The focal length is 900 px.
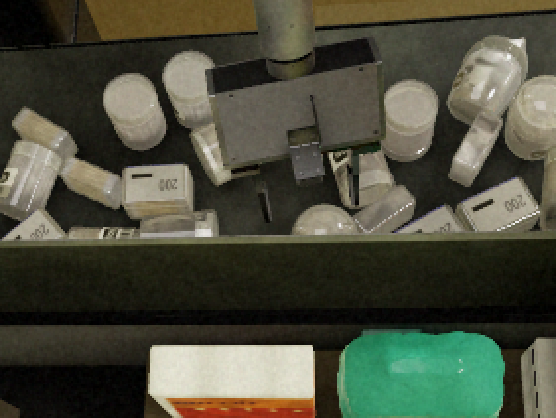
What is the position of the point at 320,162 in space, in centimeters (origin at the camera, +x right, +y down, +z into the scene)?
(3.7, -4.1, 81.5)

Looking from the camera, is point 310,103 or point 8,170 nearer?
point 310,103

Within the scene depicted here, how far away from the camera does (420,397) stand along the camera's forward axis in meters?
0.745

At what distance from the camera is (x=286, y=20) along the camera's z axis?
0.740 metres

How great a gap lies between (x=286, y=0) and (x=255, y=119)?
4.53 inches

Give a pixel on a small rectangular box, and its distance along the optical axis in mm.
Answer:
[40, 131], 1071 mm

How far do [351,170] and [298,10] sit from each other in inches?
7.38

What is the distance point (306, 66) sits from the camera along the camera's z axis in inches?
30.62

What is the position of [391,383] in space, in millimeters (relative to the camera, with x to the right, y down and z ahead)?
(93, 143, 740)

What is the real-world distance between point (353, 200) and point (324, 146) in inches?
3.47

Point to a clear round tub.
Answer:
(24, 188)

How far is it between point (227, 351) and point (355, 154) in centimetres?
22.2

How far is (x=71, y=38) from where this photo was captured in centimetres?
166.5

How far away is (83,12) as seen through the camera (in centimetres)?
172.1

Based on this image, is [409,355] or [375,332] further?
[375,332]

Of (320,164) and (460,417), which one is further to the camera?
(320,164)

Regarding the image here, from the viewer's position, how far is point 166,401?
2.539 ft

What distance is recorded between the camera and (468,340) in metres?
0.766

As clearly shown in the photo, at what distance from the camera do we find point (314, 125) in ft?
2.670
